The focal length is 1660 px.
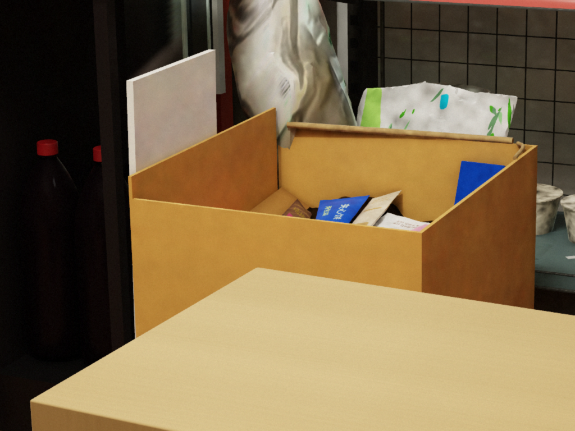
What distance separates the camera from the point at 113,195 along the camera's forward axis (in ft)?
7.182

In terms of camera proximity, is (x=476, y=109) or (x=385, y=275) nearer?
(x=385, y=275)

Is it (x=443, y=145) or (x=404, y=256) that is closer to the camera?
(x=404, y=256)

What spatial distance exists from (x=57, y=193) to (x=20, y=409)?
1.043 feet

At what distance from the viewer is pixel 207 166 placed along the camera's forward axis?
2318 mm

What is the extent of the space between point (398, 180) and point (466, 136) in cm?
13.0

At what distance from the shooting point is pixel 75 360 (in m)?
2.443

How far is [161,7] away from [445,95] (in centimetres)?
48.9

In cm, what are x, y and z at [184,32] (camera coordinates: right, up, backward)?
(-16.9, 30.0, -272.0)

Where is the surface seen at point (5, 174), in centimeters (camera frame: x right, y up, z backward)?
(-40.5, 5.9, -238.8)

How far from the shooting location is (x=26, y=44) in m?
2.400

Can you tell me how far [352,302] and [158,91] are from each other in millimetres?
915

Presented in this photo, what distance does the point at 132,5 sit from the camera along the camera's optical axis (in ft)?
9.027

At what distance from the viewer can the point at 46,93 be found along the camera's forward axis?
96.90 inches

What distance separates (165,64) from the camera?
275.4 cm

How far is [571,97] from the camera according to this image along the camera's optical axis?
2.897 m

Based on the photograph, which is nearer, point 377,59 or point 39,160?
point 39,160
